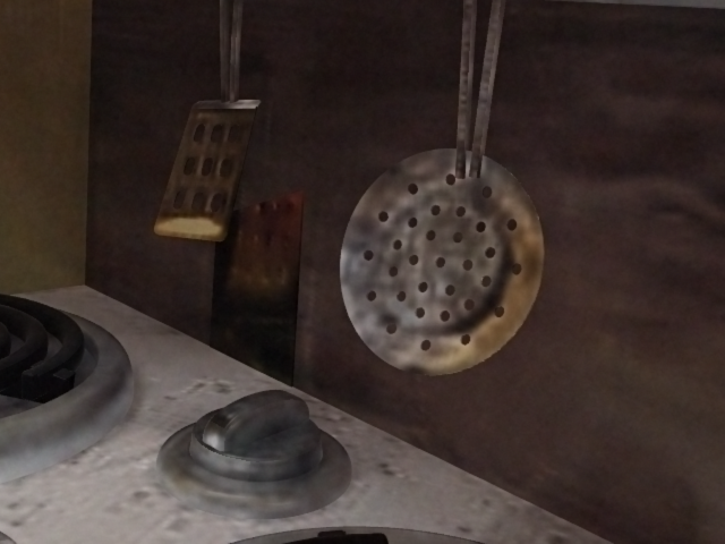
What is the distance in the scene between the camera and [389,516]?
0.221 meters

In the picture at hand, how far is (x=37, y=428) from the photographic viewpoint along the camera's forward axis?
22.6 cm

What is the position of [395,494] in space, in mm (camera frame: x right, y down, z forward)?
(9, 62, 233)

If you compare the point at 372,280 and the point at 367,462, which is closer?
the point at 372,280

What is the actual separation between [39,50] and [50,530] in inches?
8.65

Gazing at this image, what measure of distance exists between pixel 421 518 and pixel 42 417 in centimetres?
10.6

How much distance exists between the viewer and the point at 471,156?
0.564 ft

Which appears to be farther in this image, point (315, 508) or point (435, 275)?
point (315, 508)

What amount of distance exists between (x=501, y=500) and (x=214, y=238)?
0.109m

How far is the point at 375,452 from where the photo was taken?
0.256 meters

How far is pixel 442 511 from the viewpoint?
0.226m

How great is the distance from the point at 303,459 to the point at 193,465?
0.029 m

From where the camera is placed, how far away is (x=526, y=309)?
16.2 cm

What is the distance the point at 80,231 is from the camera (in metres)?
0.381

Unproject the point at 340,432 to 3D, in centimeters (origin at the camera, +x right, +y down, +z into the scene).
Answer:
(-0.7, 5.1, 26.7)

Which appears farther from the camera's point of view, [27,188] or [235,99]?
[27,188]

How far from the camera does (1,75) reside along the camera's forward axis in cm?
33.9

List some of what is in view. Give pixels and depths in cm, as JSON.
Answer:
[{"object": "skimmer ladle", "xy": [519, 244], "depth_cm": 16.6}, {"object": "stove knob", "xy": [280, 422], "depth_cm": 23.5}, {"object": "slotted spatula", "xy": [210, 186], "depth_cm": 23.8}]
